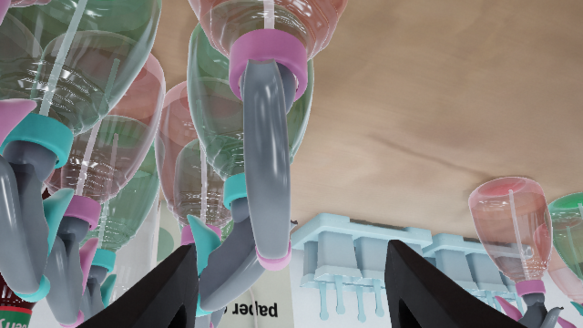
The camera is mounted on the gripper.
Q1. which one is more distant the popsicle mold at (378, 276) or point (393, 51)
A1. popsicle mold at (378, 276)

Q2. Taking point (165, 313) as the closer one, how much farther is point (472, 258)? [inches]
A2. 25.6

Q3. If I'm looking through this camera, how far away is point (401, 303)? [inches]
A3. 4.0

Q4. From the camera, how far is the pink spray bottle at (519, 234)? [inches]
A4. 19.7

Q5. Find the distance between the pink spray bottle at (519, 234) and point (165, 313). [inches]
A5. 19.8

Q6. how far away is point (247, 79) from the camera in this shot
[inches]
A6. 4.9

